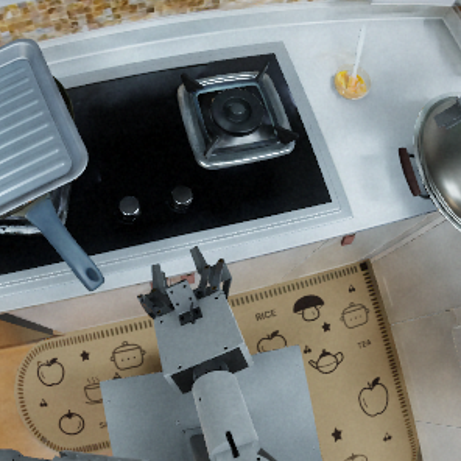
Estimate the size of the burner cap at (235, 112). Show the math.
True size ≈ 11.6 cm
Opposite edges: (210, 112), (262, 112)
Apparent size = 262 - 210 = 52 px
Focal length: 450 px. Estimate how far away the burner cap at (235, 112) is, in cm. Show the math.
Depth = focal length · true size / apparent size = 450 · 11.6 / 52 = 100.4 cm
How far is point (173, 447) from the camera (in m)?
1.120
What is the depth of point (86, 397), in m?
1.536
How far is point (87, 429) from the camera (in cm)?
150.0
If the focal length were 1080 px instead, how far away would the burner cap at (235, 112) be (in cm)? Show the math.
Depth = focal length · true size / apparent size = 1080 · 11.6 / 52 = 240.9 cm
